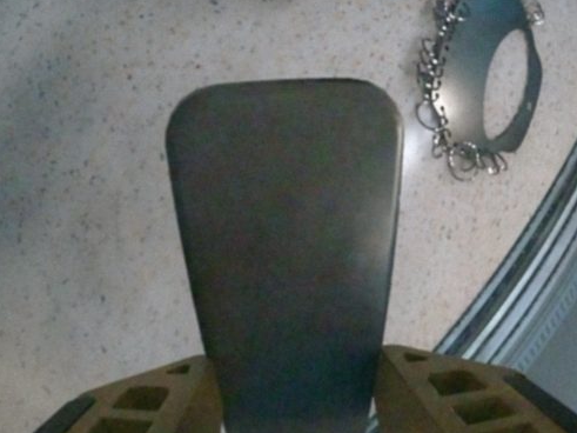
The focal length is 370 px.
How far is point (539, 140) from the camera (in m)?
0.26
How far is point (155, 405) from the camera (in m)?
0.07
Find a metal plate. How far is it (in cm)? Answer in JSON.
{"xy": [456, 70], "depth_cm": 21.7}
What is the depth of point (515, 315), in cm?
31.6
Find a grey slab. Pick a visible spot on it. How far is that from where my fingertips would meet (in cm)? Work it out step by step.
Where the fingertips would meet: pixel (293, 366), depth ≈ 9.7 cm
Grey slab: pixel (328, 159), depth ≈ 6.3 cm
Ahead = object depth - fingertip depth = 6.3 - 9.7 = -3.4 cm
Right of the fingertips ≈ 0.5 cm
Down from the fingertips ≈ -4.6 cm
Straight-line distance = √(ahead² + right² + down²) = √((-3.4)² + 0.5² + (-4.6)²) = 5.7 cm
